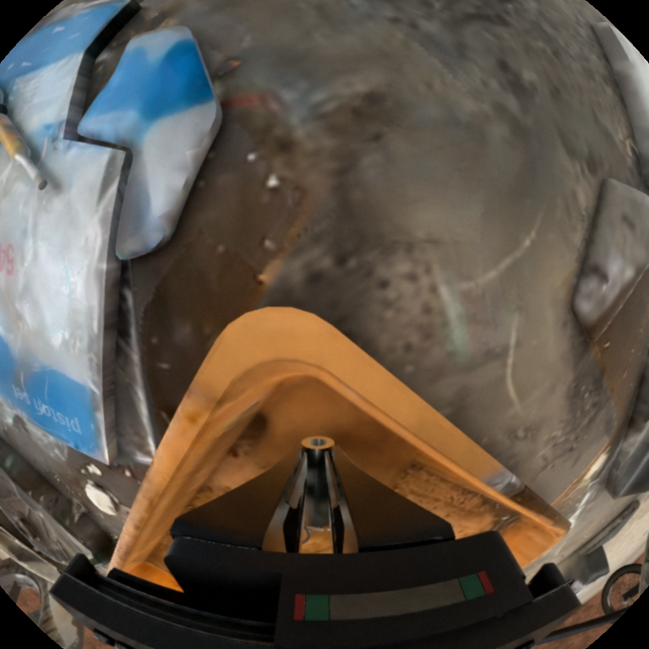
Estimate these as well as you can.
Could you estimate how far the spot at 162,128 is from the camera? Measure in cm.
Close to 8.4cm.
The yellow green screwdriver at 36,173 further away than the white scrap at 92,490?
nope
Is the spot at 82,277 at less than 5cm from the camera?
nope
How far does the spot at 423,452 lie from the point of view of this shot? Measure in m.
Depth: 0.138m.
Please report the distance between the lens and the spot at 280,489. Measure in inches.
Close to 2.7in.
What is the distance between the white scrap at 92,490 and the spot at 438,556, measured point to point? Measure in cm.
26.1cm
